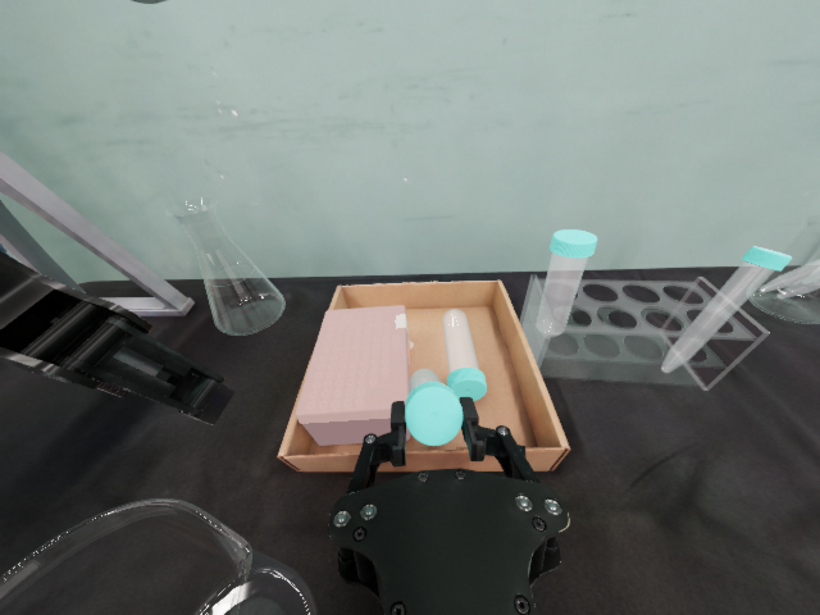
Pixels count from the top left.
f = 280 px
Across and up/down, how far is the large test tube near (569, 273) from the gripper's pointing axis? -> Right 5.0in, up 2.6in.
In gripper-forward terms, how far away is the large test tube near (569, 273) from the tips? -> Around 3.9in.
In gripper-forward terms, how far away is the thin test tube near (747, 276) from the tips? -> Around 2.4in.
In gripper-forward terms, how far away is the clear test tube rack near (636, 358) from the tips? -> Around 2.8in.
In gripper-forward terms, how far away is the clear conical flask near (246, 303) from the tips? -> Around 6.7in.
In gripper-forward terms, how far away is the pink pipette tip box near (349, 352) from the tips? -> Around 2.9in.
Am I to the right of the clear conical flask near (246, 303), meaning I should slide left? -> Yes.
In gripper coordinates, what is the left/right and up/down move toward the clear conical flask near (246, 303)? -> Left 8.0in, up 0.6in.
